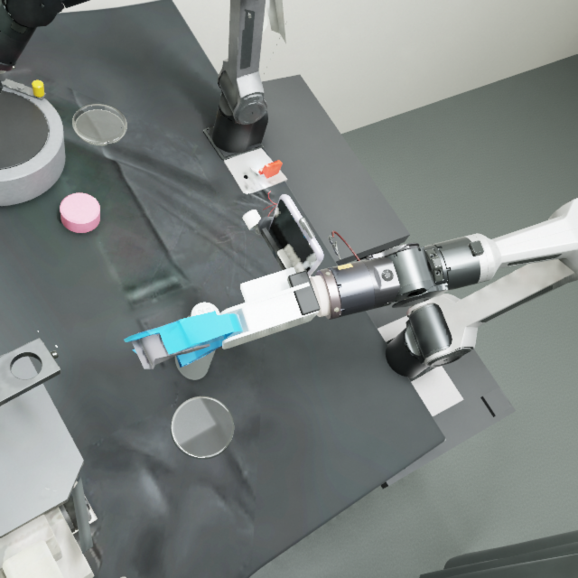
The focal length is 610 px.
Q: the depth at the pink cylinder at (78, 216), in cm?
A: 98.1
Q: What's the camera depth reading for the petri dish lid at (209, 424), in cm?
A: 89.6
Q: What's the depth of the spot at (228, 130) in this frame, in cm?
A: 111.8
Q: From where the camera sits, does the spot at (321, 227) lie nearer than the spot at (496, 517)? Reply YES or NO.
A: YES
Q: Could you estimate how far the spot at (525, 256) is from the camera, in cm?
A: 70.3
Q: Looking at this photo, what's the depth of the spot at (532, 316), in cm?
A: 212.8
